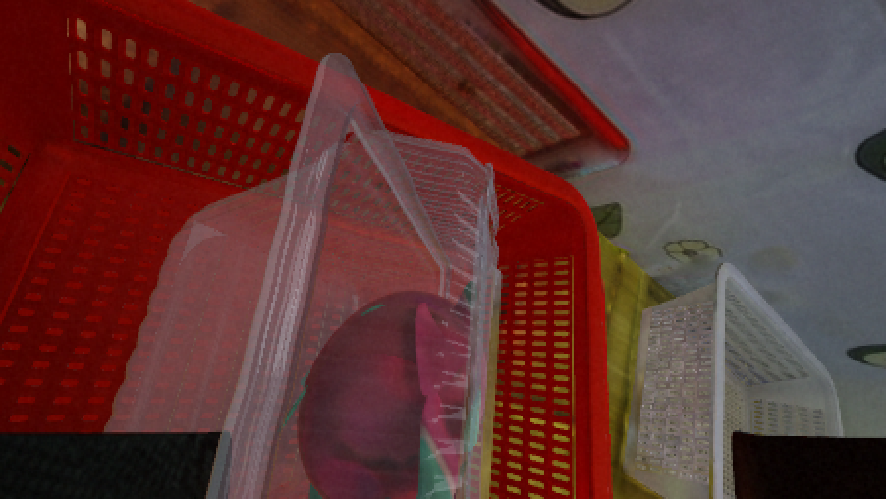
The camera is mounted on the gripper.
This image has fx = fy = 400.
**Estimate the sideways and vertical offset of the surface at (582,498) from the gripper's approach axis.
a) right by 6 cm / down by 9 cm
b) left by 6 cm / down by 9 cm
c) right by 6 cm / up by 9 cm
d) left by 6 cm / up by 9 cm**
a

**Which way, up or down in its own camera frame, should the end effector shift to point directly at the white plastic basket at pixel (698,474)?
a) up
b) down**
b

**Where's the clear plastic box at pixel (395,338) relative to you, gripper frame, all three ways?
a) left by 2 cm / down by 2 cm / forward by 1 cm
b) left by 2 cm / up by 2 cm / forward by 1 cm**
b

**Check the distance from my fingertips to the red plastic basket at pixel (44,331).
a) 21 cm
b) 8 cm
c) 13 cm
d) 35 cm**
a

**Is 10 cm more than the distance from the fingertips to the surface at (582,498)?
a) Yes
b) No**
b

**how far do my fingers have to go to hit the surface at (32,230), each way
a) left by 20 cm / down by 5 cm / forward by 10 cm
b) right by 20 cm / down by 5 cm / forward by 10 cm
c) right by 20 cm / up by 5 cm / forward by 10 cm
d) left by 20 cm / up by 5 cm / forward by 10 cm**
d

